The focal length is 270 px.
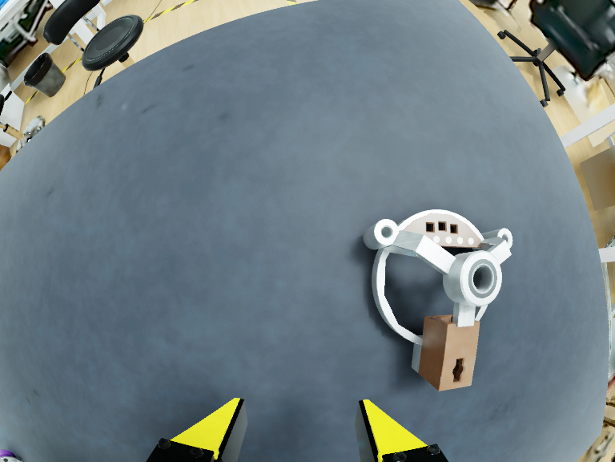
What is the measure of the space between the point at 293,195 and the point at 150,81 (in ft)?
0.633

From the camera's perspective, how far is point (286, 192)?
0.625 feet

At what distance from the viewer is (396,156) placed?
7.71 inches

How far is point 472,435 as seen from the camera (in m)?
0.160

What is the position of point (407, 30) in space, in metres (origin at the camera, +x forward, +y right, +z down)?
(0.220, 0.109, -0.216)

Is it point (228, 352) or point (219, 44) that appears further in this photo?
point (219, 44)

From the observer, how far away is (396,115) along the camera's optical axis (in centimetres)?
20.1

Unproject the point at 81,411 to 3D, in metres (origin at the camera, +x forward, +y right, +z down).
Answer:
(0.157, -0.228, 0.182)

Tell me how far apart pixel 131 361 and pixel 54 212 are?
0.171 metres

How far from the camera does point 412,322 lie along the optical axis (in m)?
0.177

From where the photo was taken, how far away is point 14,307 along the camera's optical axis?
0.170m

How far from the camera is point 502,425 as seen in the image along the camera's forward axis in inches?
6.29

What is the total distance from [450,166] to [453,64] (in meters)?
0.127

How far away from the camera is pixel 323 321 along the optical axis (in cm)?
17.7

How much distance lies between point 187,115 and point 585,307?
1.496 feet

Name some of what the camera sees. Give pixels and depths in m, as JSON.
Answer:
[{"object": "housing", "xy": [451, 350], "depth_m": 0.129}]

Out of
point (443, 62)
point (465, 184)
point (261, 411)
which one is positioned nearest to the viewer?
point (261, 411)

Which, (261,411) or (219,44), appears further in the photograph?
(219,44)
